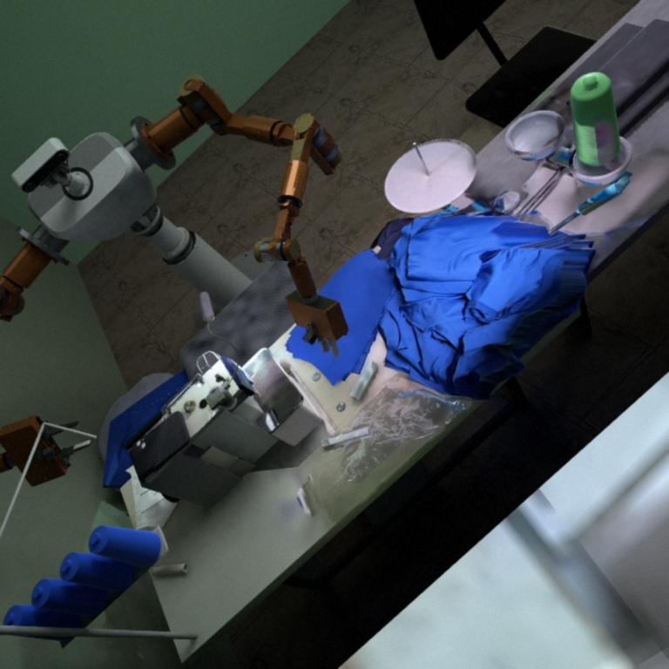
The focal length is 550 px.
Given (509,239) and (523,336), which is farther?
(509,239)

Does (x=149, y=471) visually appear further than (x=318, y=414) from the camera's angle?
No

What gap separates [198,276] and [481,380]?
4.178 ft

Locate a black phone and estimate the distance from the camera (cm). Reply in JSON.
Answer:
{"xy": [169, 439], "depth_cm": 123.4}

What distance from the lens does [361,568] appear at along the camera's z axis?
6.447ft

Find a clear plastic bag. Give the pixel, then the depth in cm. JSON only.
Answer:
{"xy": [389, 428], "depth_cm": 127.8}

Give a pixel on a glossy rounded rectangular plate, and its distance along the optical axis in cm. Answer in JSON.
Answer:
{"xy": [266, 374], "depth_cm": 139.8}

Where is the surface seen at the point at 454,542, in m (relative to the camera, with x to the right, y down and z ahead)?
(0.405, 0.703, 1.858)

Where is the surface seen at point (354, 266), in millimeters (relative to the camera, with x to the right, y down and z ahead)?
(57, -192, 1541)

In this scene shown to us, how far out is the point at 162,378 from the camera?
2266mm

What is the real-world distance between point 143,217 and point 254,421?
0.92 m

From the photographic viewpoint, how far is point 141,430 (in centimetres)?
129.2

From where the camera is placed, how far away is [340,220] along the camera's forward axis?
9.268ft

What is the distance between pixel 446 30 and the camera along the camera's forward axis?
1987 millimetres

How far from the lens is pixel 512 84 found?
6.677ft

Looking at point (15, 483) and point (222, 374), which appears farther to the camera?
point (15, 483)

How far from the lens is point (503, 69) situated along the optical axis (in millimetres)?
2091

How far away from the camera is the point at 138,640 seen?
5.578ft

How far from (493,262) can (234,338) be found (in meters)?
0.99

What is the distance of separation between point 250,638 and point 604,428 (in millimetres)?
1471
